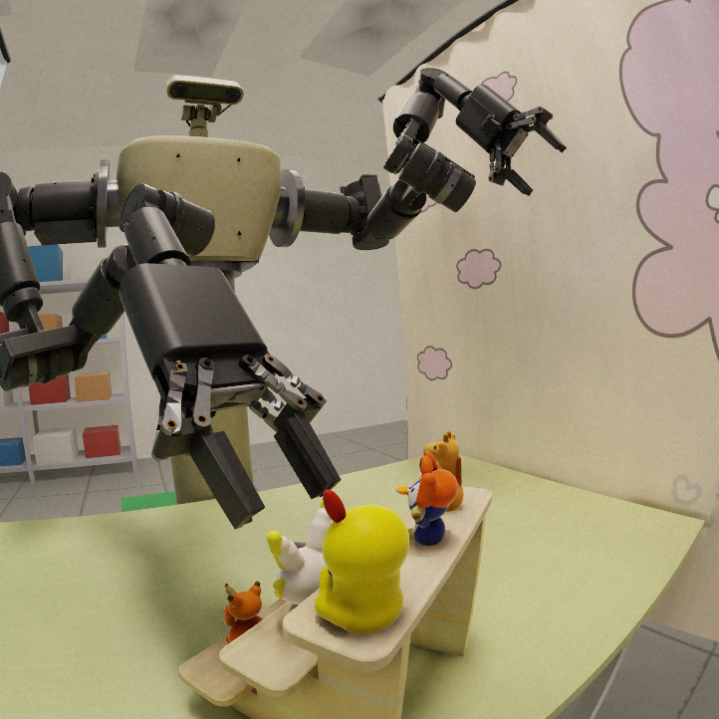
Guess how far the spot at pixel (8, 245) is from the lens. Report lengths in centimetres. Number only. 42.4
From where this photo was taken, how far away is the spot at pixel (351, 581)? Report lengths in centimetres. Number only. 14.1
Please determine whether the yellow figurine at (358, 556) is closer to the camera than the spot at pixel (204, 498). Yes.
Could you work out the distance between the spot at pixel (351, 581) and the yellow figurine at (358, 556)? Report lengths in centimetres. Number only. 1.3
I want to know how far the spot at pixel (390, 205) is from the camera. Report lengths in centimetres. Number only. 69.8
